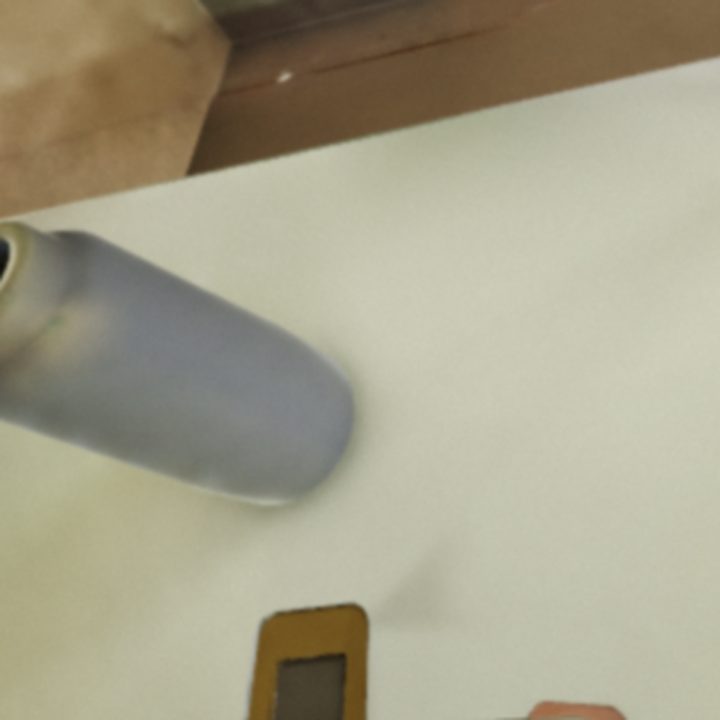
**How distant is the point at <148, 354> from the point at <245, 455>, in cm?**
5.5 centimeters

**Which is the far one, the point at <271, 368> or the point at <123, 317>?**
The point at <271, 368>

**Of the point at <381, 28> and the point at <245, 455>, which has the smaller depth?**
The point at <245, 455>

**Does the point at <148, 354> lie farther from the camera than the point at <714, 33>? Write 1 for yes and 0 for no.**
0

**What distance is there between the point at <381, 28> and the point at <271, 368>, in cm?**
172.5 centimeters

**Tell me the distance from the viewpoint to the point at <467, 100>. In cm, please.**
127.0 centimeters

